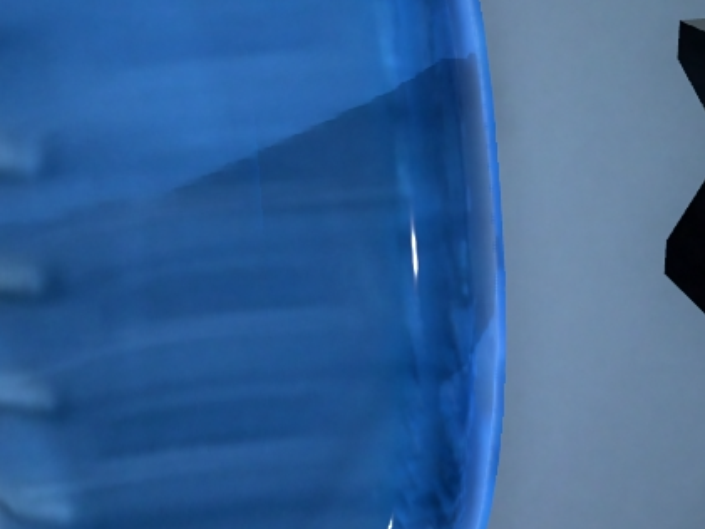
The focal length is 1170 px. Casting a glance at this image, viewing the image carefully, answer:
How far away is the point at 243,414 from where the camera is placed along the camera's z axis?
106mm

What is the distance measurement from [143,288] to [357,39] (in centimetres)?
3.0

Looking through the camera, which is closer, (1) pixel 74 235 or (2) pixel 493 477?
(1) pixel 74 235

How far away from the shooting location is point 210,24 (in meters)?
0.105

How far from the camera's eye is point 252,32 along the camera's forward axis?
0.106 meters

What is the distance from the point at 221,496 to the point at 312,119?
3.5 centimetres

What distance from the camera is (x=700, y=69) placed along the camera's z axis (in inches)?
3.55

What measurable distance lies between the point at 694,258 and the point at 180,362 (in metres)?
0.045

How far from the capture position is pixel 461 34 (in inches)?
4.48

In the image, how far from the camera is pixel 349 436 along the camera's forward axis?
107mm

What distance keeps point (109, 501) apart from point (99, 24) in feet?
0.142

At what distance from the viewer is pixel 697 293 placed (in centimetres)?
9.4

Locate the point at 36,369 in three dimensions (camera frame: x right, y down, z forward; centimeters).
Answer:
(-2.9, 1.0, 10.5)

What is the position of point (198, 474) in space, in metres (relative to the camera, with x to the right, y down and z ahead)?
(-0.014, 0.019, 0.106)

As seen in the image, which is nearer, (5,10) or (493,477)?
(5,10)

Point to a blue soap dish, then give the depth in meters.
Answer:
(186, 200), 0.105 meters

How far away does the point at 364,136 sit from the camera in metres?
0.107
